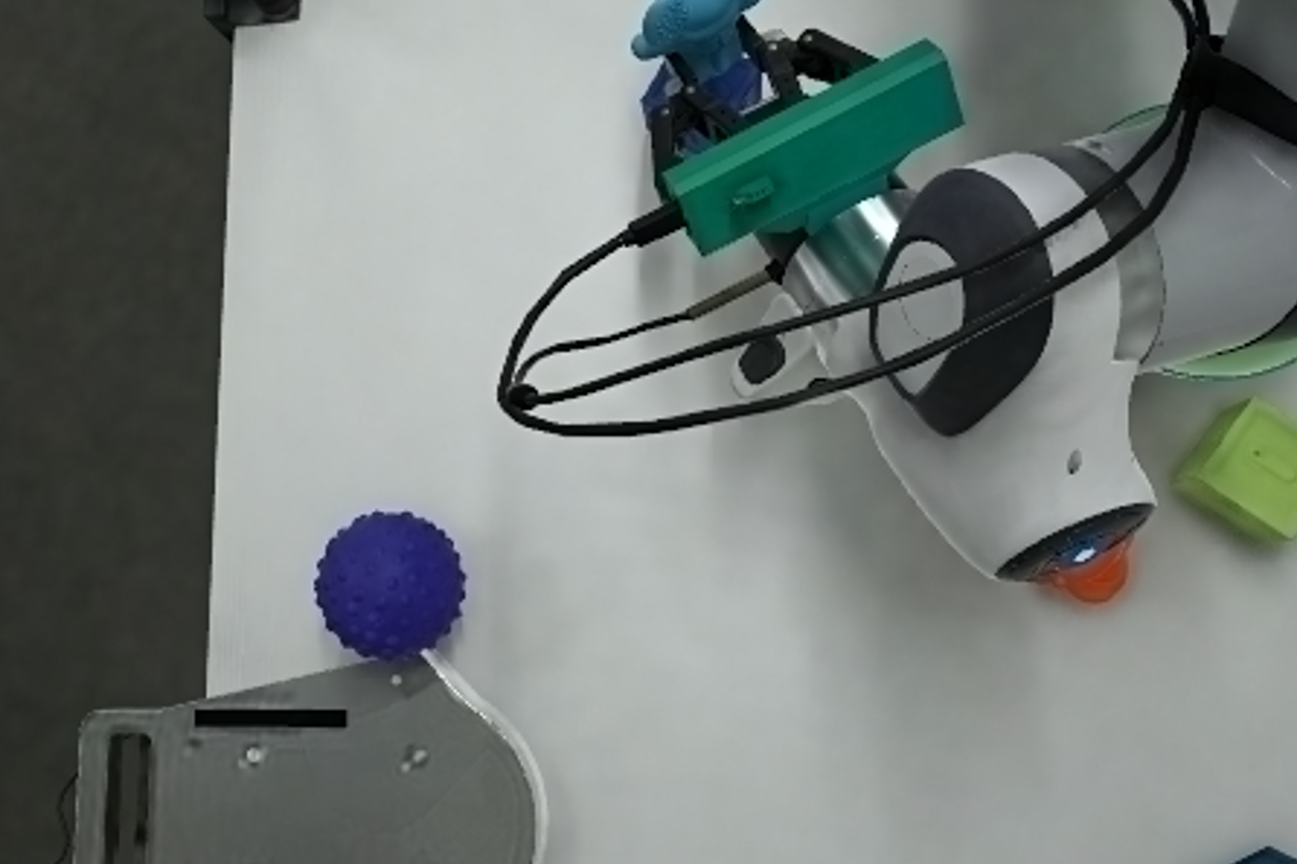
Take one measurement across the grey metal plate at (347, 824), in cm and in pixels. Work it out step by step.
True size ≈ 28.1 cm
Opposite edges: (75, 809), (540, 832)
Size in pixels = √((540 - 75)² + (832 - 809)²) = 466 px
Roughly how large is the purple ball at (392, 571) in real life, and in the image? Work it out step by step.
True size ≈ 8.2 cm
Opposite edges: (378, 658), (402, 512)
Size in pixels = √((402 - 378)² + (658 - 512)²) = 148 px
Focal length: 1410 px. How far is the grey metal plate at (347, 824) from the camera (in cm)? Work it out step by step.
Distance = focal length × true size / size in pixels = 1410 × 28.1 / 466 = 85.0 cm
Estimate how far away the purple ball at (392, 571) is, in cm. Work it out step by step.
Distance = focal length × true size / size in pixels = 1410 × 8.2 / 148 = 78.1 cm
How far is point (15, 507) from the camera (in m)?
1.72
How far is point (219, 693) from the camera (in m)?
0.87
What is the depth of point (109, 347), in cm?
174.0
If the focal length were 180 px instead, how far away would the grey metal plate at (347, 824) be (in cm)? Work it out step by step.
Distance = focal length × true size / size in pixels = 180 × 28.1 / 466 = 10.9 cm
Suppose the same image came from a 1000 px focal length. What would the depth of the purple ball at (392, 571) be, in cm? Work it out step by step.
Distance = focal length × true size / size in pixels = 1000 × 8.2 / 148 = 55.4 cm
